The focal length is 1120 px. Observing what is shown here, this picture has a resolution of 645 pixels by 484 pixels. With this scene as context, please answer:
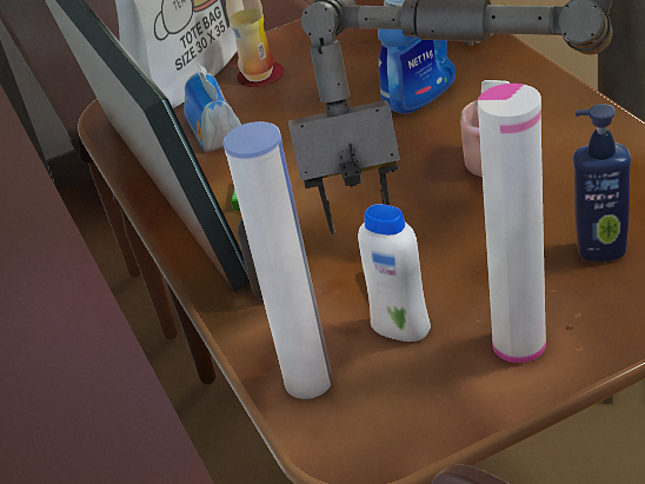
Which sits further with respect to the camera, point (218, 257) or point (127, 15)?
point (127, 15)

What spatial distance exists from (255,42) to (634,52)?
28.58 inches

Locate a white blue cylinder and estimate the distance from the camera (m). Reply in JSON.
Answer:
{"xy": [290, 306], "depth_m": 1.404}

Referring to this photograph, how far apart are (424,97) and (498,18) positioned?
1.629ft

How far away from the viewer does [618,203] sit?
155.8cm

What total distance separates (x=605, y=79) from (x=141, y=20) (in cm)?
91.8

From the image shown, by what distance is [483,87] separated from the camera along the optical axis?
1819mm

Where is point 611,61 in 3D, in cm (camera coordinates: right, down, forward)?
(56.5, -35.2, 219.4)

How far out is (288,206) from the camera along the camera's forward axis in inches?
52.27

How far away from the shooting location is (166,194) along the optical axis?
1875 mm

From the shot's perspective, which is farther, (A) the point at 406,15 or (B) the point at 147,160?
(B) the point at 147,160

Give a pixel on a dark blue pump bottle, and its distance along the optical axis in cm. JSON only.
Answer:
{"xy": [606, 213], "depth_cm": 156.8}

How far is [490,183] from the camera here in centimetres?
132.7

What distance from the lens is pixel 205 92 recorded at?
2.020m

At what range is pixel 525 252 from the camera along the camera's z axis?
137.7 centimetres

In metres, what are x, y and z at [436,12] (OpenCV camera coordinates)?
(0.155, -0.314, 1.534)

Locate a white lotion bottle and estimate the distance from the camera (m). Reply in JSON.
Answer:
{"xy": [387, 287], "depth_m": 1.501}

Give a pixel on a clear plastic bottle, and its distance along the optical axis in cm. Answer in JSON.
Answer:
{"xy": [257, 66], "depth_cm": 215.7}

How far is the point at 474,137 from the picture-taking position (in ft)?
5.863

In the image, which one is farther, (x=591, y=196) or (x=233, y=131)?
(x=591, y=196)

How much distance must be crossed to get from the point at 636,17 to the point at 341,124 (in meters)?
0.788

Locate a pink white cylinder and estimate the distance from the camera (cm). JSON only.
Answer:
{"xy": [513, 224], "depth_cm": 134.8}
